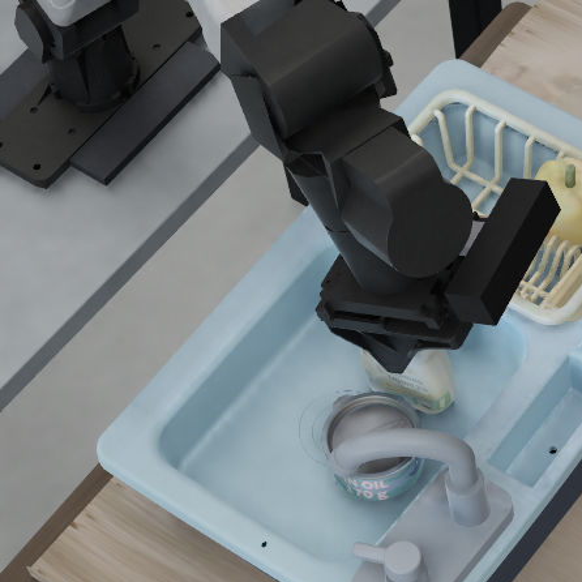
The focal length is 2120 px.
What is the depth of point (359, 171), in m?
1.159
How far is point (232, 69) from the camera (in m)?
1.198
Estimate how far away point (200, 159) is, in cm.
160.6
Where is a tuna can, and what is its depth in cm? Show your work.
Pixel: (352, 486)
Endpoints: (343, 489), (420, 474)
Span in pixels = √((420 − 343)² + (489 − 474)²) = 78 px
Actual span ≈ 5.1 cm
Depth = focal length × actual span ÷ span in pixels = 2120 × 5.1 ÷ 78 = 138.6 cm
